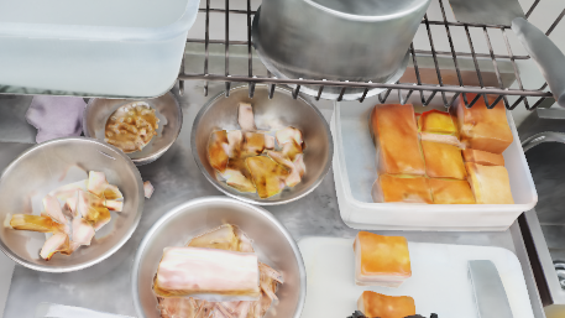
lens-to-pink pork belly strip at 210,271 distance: 0.853 meters
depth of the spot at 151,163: 1.031 meters
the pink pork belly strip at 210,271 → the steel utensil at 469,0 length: 0.523 meters
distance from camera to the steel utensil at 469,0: 0.717 meters
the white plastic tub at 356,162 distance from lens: 1.093 meters
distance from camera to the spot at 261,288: 0.905 meters
